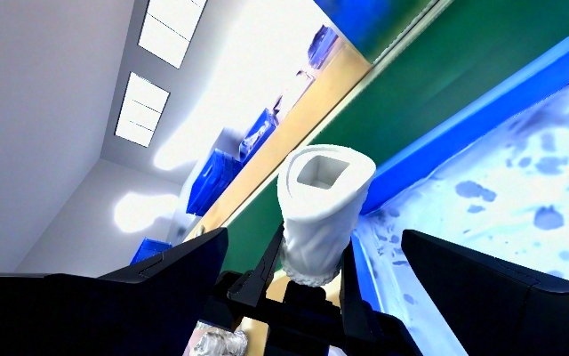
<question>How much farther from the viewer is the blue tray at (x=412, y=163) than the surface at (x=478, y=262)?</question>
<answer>29.8 centimeters</answer>
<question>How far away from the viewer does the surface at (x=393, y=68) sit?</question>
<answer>61.0 centimeters</answer>
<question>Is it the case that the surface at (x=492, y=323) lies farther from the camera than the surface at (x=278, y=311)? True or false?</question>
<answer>false</answer>
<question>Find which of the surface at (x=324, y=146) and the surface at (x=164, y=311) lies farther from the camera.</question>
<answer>the surface at (x=324, y=146)</answer>
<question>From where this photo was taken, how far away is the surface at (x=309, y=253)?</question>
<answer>16.4 centimeters</answer>
